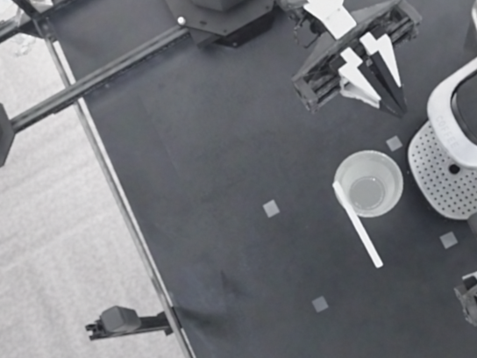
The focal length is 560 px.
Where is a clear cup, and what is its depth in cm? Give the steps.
Position in the image: (379, 177)
Opposite edges: (344, 207), (391, 160)
Apparent size = √((391 − 344)² + (207 − 160)²) = 66 px
Real size ≈ 9.5 cm
Depth = focal length × real size / apparent size = 560 × 9.5 / 66 = 80.6 cm
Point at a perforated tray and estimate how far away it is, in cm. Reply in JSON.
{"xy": [450, 181], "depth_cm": 81.5}
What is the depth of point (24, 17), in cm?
96.8
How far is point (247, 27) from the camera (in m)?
0.94
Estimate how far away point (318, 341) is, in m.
0.85
